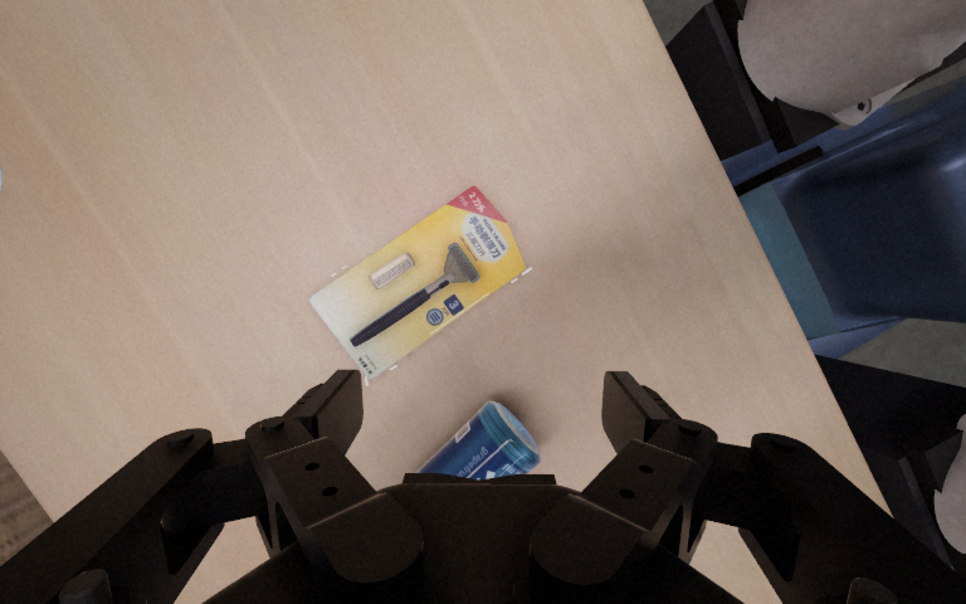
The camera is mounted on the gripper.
Operator: To get the tool pointing straight at the yellow blister pack at [467, 244], which way do I go and by how much, in centimetres? Use signs: + is right and up.
Robot: (-1.6, +3.6)
Operator: Relative move from jaws to the surface at [694, 58], in centimetres? Use signs: + is right and up and forward.
Robot: (+21.5, +22.0, +32.5)
Operator: Compute the distance along the gripper's forward axis from the finger tips to the yellow blister pack at [467, 244]. (Unit: centimetres)
Robot: 23.7
Operator: How far apart are the jaw tips and the surface at [45, 337], in centimetres?
Robot: 43.1
